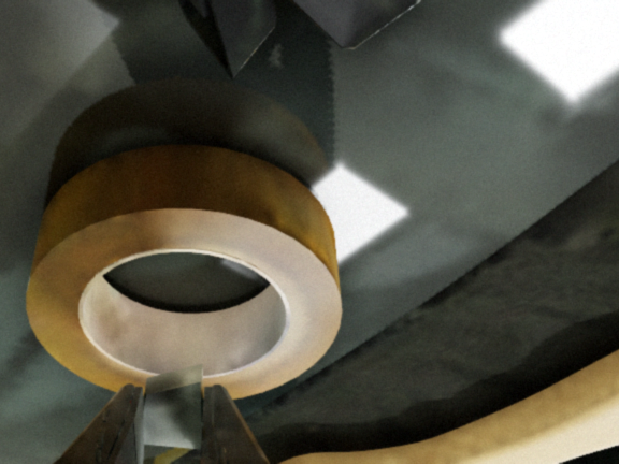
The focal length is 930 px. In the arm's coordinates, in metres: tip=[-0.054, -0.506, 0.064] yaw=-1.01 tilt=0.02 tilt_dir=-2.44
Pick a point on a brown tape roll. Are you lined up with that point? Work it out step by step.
Brown tape roll: at (128, 339)
Going straight down, the gripper lands at: (179, 238)
Offset right in the picture ≈ -0.009 m
Offset up in the picture ≈ -0.016 m
Picture right, in the arm's axes = (cos(yaw), sin(yaw)) = (cos(-1.01), sin(-1.01)) = (0.532, -0.847)
Picture up, in the arm's axes = (-sin(yaw), cos(yaw)) = (0.847, 0.532)
Move = offset right × picture right + offset up × picture up = -0.009 × (0.532, -0.847) + (-0.016) × (0.847, 0.532) = (-0.018, -0.001) m
New position = tip + move = (-0.054, -0.506) + (-0.018, -0.001) = (-0.072, -0.507) m
Distance to move = √((-0.018)² + (-0.001)²) = 0.018 m
Lined up (within 0.02 m)? 0.018 < 0.02, so yes
